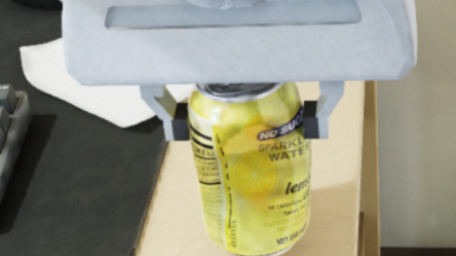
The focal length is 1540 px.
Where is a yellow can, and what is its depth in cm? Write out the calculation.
Position in the image: (239, 149)
Opposite edges: (195, 172), (311, 170)
Apparent span = sqrt((311 - 195)^2 + (172 - 170)^2) = 116 px
Real span: about 7.1 cm
Distance from the camera = focal length * real span / apparent span = 1540 * 7.1 / 116 = 94.3 cm
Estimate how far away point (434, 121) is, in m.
1.834
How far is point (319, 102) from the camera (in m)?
0.898
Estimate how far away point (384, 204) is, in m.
1.921
